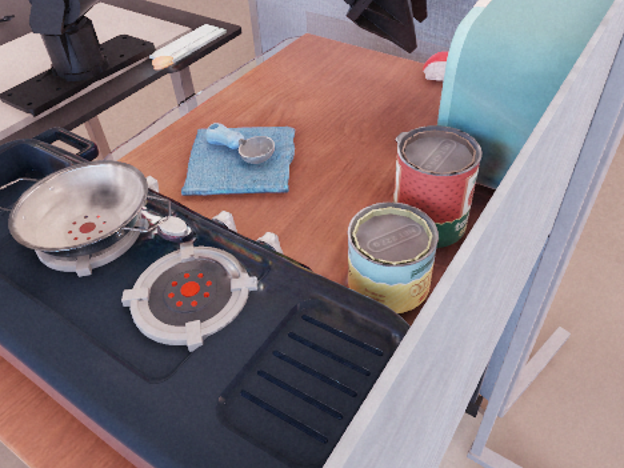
the silver metal wok near <98, 194> depth (cm)	44.0
direct distance the silver metal wok near <98, 194>–the surface at <287, 174> (cm)	17.2
the surface at <411, 443> distance from the surface at <554, 267> (cm)	47.3
camera depth of the surface at <411, 443> (cm)	22.9
